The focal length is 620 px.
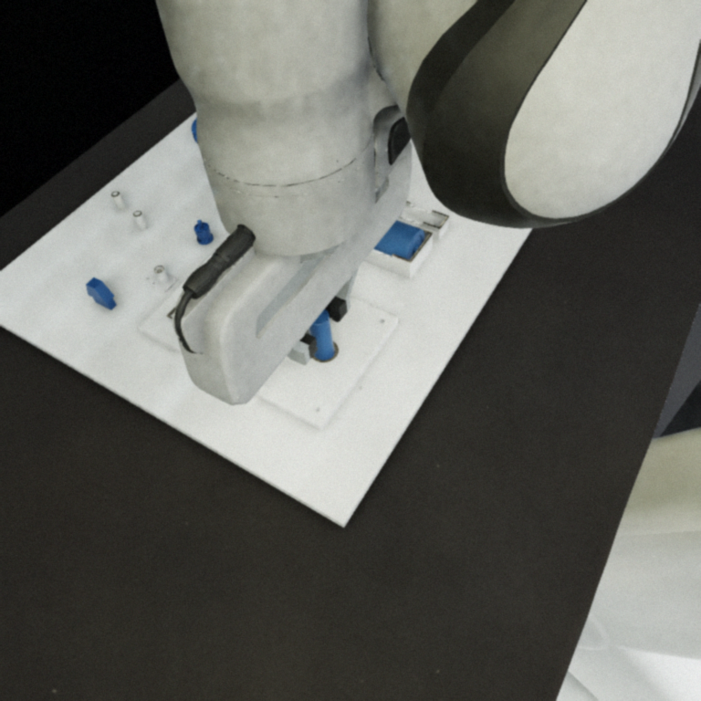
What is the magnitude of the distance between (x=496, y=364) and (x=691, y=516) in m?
0.172

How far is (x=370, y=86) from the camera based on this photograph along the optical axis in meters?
0.284

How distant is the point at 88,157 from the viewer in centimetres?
64.8

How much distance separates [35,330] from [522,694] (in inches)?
17.23

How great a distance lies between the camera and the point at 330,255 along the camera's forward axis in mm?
371

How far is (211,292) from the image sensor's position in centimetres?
30.5

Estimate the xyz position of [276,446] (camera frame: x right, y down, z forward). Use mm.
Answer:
(-51, 67, 427)

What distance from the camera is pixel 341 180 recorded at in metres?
0.294

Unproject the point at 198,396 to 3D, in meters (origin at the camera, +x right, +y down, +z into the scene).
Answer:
(-0.112, 0.034, 0.455)

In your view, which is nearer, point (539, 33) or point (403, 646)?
point (539, 33)

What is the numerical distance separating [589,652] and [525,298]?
0.454m

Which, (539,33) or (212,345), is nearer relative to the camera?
(539,33)

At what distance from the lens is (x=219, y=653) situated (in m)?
0.358

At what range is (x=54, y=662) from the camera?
0.361m

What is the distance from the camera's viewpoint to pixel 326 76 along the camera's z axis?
250 mm

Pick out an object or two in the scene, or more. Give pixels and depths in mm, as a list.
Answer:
- small blue block [93,287]: 492 mm

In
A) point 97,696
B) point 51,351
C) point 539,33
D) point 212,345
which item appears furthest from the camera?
point 51,351

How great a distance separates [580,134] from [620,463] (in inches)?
11.12
